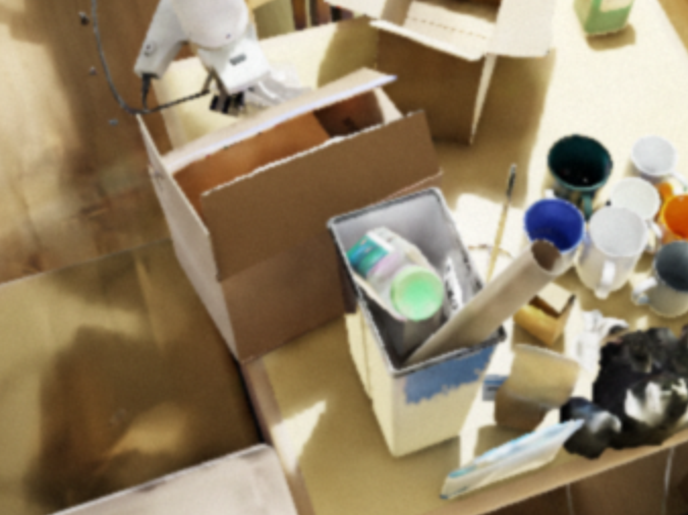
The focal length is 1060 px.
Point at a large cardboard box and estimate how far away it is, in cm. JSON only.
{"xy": [261, 186], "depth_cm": 129.7}
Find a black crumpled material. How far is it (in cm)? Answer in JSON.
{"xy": [656, 397], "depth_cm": 136.5}
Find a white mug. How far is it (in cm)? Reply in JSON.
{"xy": [654, 159], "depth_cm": 173.8}
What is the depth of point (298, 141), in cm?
153.8
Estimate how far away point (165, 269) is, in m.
1.947
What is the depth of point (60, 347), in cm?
186.8
